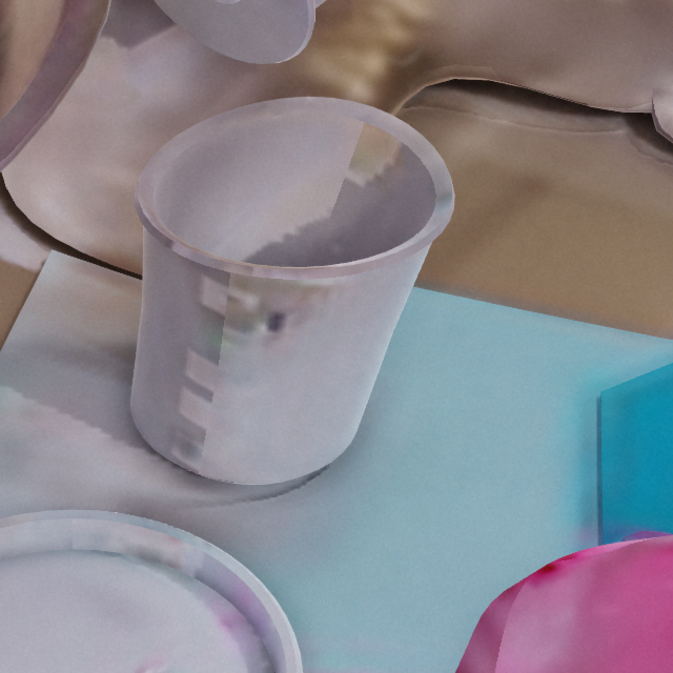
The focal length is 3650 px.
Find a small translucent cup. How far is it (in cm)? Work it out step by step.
Location: (243, 230)
Opposite edges: (177, 464), (338, 99)
Size in pixels = sqrt((338 - 177)^2 + (464 - 99)^2) = 399 px
Physical size ≈ 6.5 cm
Depth = focal length * physical size / size in pixels = 3650 * 6.5 / 399 = 59.5 cm
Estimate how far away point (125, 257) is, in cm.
63.7
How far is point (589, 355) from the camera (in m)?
0.625
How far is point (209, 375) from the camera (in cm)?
58.0
